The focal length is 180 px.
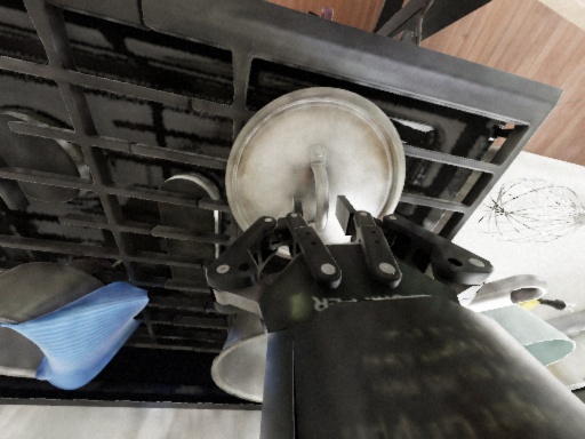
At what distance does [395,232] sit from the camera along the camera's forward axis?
122 millimetres

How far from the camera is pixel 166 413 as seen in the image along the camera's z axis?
30.3 centimetres

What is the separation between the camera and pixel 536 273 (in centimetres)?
33.3

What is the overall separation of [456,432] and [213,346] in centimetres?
46.2

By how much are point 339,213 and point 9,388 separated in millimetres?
625

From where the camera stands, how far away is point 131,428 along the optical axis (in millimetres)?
285

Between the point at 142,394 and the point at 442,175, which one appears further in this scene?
the point at 142,394

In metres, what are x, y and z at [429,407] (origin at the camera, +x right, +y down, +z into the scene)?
(0.021, 0.029, 0.027)

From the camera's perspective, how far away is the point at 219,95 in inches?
8.07

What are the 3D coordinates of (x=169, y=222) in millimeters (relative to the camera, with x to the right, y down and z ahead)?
(-178, 4, 257)

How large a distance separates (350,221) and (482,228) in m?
0.290

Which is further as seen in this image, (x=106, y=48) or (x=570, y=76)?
(x=570, y=76)

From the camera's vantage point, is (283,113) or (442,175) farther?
(442,175)

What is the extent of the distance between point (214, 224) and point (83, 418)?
37.9cm

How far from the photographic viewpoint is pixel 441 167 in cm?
23.2

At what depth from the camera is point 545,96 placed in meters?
0.167

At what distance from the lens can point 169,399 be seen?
34.0cm
